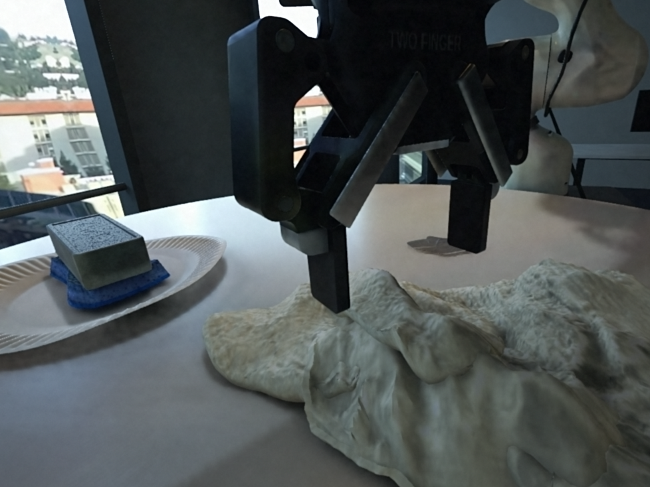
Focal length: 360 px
**Question:** Need depth of the surface at <411, 474> from the camera.
(1) 27 centimetres
(2) 14 centimetres
(3) 7 centimetres
(4) 55 centimetres
**Answer:** 2

**Question:** Please report the distance between the lens and the surface at <623, 422>.
(1) 13 centimetres
(2) 28 centimetres
(3) 6 centimetres
**Answer:** 1

**Question:** Tell me the distance from the viewpoint to the surface at <487, 55>.
(1) 25 centimetres
(2) 15 centimetres
**Answer:** 2

**Question:** Next: the surface at <444, 322> or the surface at <127, 62>, which is closer to the camera?
(1) the surface at <444, 322>
(2) the surface at <127, 62>
**Answer:** 1

